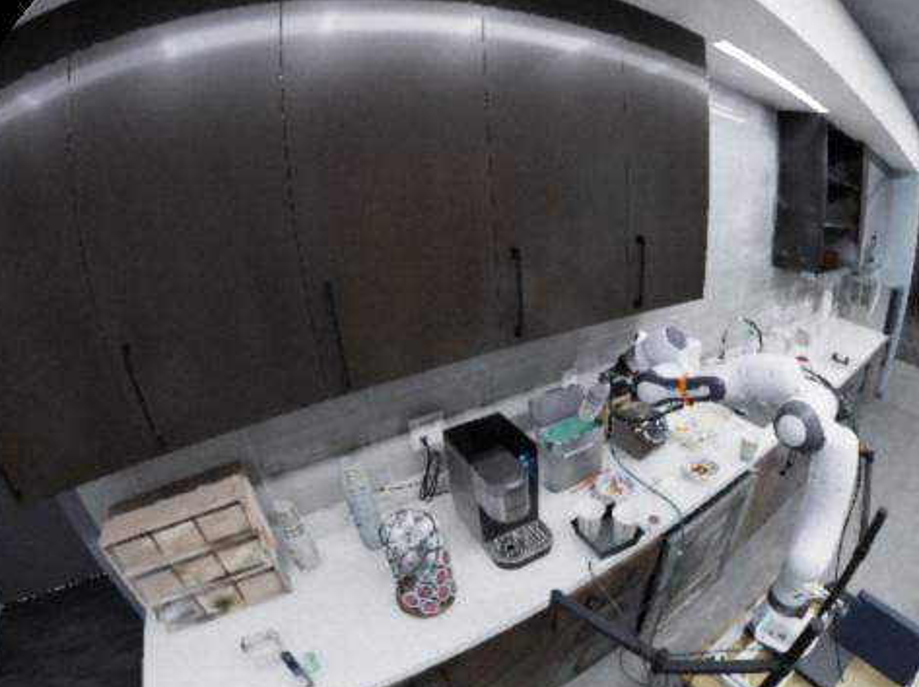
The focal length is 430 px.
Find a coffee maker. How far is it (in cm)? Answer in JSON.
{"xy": [508, 480], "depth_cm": 106.7}
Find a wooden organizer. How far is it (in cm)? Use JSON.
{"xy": [210, 528], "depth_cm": 91.9}
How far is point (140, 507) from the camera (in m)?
0.86
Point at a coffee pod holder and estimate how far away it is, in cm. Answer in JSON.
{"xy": [416, 592], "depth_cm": 99.9}
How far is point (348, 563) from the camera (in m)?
1.23
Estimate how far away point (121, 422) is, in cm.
61.9
